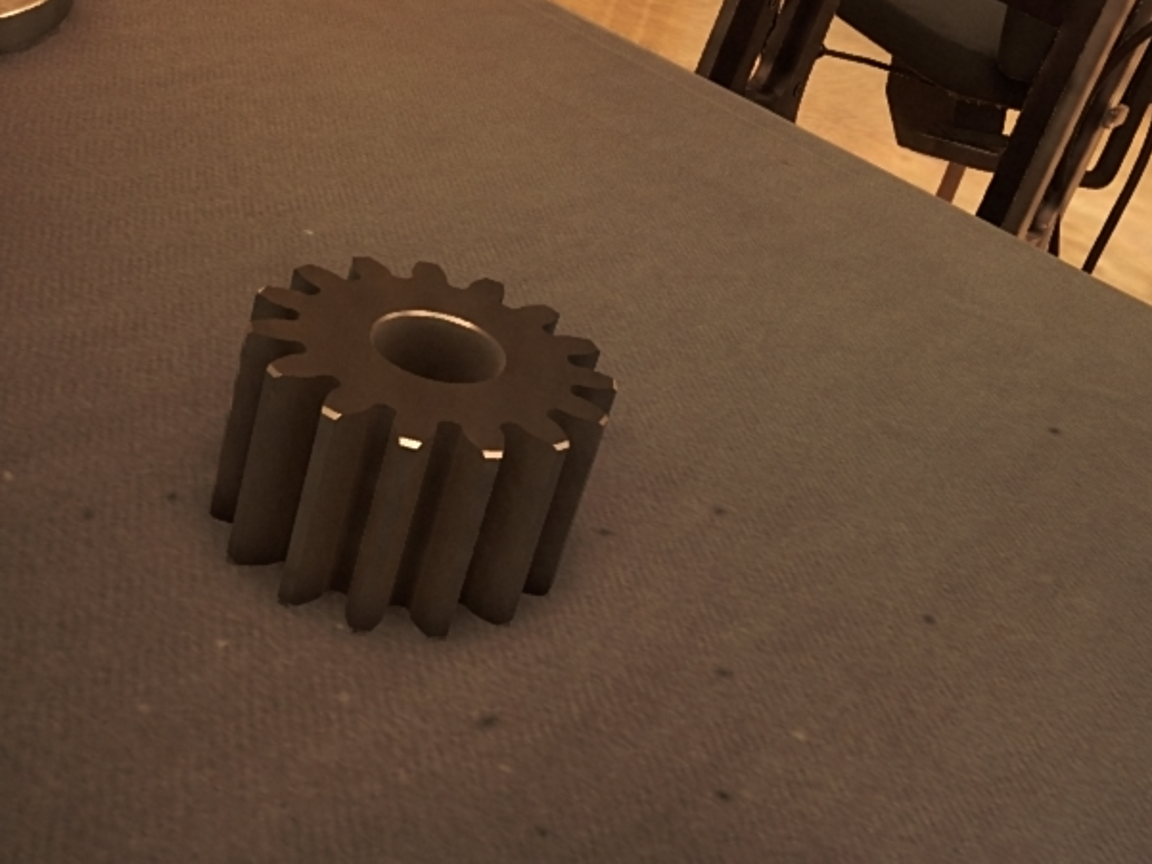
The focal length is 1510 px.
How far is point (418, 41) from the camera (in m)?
0.342
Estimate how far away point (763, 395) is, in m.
0.244
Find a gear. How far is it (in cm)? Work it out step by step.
Pixel: (363, 477)
Edge pixels: (232, 394), (580, 503)
Size in the image = √((580 - 232)² + (503 - 394)²) = 365 px
Actual size ≈ 4.1 cm
Distance from the camera = focal length · actual size / size in the image = 1510 · 4.1 / 365 = 17.0 cm
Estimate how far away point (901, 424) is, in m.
0.251
